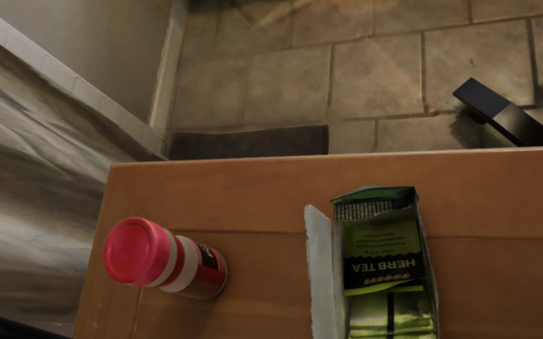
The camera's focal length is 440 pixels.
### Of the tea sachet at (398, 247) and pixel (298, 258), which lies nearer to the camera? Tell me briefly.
Closer: the tea sachet at (398, 247)

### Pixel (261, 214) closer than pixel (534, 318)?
no

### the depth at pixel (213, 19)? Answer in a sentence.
It's 1820mm away.

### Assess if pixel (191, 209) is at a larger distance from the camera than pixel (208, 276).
yes

